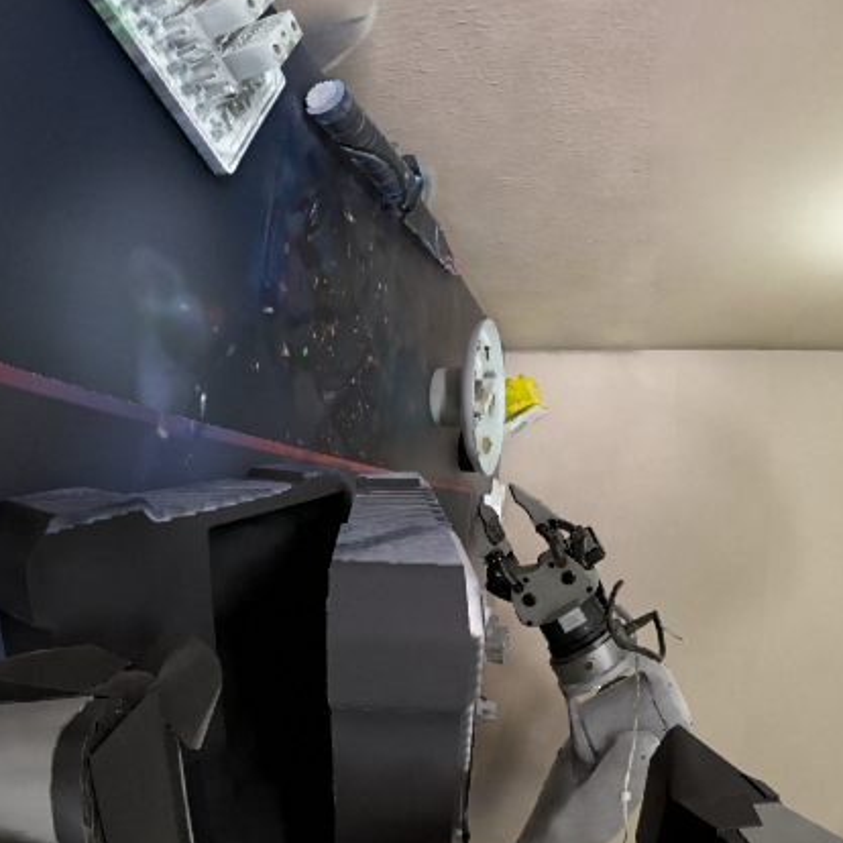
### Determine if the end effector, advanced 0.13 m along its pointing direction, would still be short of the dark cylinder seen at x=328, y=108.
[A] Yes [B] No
[A] Yes

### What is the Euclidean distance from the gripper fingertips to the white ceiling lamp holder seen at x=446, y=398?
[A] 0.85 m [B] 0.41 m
[B] 0.41 m

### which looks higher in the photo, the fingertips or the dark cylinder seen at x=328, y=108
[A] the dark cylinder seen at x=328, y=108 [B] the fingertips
[A] the dark cylinder seen at x=328, y=108

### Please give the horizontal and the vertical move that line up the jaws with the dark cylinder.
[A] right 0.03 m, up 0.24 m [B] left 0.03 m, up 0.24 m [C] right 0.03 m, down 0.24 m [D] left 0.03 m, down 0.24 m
[B] left 0.03 m, up 0.24 m

